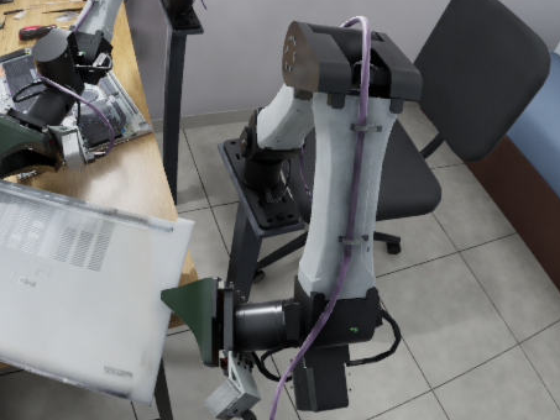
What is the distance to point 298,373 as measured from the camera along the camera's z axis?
48.2 centimetres

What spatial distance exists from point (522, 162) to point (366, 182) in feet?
5.754

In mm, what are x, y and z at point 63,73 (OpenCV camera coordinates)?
(-322, -198, 618)

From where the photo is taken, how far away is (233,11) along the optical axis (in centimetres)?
159.9

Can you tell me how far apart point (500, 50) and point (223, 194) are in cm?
109.7

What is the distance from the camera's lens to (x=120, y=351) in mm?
530

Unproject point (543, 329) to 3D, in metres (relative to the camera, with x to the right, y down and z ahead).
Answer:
(1.029, 0.474, 1.586)

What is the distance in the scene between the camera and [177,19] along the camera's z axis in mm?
1077

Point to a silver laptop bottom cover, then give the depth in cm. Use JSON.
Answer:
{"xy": [95, 320], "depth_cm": 54.3}

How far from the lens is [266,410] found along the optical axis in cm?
124.9

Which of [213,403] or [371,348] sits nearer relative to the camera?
[213,403]

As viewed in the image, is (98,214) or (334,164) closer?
(334,164)

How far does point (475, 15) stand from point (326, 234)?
1056 millimetres

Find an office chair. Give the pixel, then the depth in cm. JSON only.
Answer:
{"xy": [480, 51], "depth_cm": 113.0}

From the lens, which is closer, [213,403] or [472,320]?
[213,403]

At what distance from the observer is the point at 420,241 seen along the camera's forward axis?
5.822 ft

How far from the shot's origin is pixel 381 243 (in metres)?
1.730

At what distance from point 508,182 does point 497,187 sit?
76mm

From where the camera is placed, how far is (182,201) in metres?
1.692
